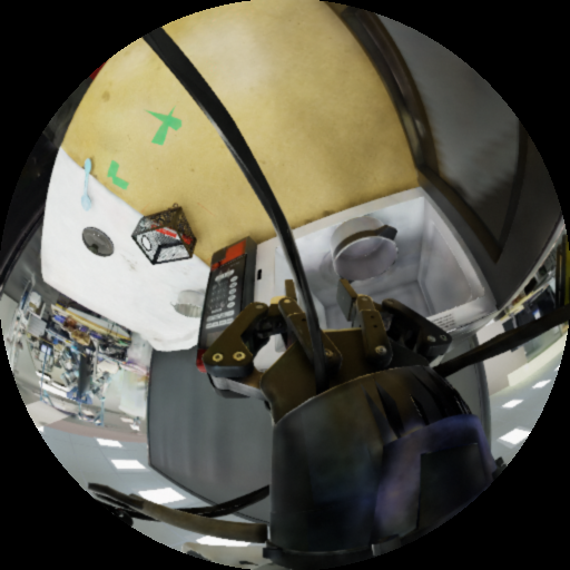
At what distance from the camera does the black mesh basket at 177,214 appear?
=> 325 millimeters
Estimate the depth separation of the spot at pixel 186,323 relative to the pot lid at 92,243.
=> 522 millimeters
How far back from the lens is the spot at pixel 393,363?
=> 77 millimeters
Compare the depth of the spot at pixel 402,198 and the spot at pixel 95,257; which is closer to the camera?
=> the spot at pixel 402,198
